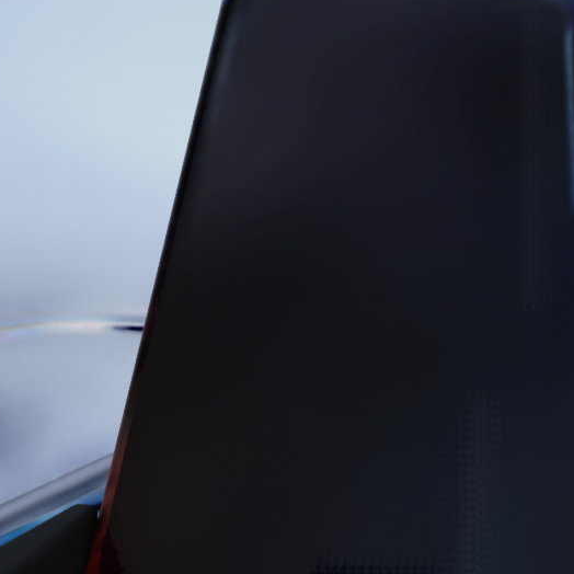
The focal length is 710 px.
Depth reading at the spot at pixel (x=518, y=400)?
A) 7 cm
B) 4 cm
C) 11 cm
Answer:
C
I want to know how far the spot at pixel (x=352, y=512) is from the camera.
A) 11 cm
B) 1 cm
C) 5 cm
D) 2 cm
Answer:
A
Is the black smartphone at pixel (x=348, y=573) or the spot at pixel (x=104, y=144) the nearer one?
A) the black smartphone at pixel (x=348, y=573)
B) the spot at pixel (x=104, y=144)
Answer:
A
